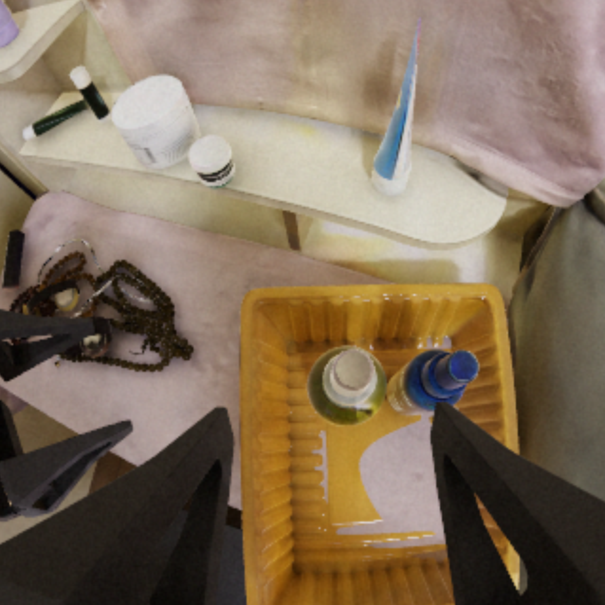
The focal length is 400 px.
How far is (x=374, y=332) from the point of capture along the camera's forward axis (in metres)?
0.343

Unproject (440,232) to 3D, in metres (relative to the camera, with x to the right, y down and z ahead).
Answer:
(0.102, -0.052, 0.279)

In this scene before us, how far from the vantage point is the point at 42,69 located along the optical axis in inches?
13.04

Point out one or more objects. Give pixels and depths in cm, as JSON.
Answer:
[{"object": "white cream jar", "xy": [175, 139], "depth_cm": 28.8}, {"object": "dark bead necklace", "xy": [158, 338], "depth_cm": 35.6}]

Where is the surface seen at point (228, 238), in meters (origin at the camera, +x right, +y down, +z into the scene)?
(-0.075, -0.065, 0.395)

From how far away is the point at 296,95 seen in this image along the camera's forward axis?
294 millimetres

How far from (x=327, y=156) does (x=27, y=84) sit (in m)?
0.347

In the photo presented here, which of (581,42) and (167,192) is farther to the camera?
(167,192)

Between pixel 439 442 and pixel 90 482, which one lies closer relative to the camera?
pixel 439 442

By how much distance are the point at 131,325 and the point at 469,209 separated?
1.075 feet

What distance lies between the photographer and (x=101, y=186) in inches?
17.34

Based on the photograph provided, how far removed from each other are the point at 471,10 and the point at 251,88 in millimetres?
190

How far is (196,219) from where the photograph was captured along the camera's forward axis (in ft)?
1.354

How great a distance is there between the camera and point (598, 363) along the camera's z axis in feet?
0.678

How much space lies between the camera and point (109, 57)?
0.312 metres

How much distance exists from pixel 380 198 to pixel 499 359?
0.156m

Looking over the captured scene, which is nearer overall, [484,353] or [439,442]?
[439,442]

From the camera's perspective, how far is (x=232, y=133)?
0.323 m
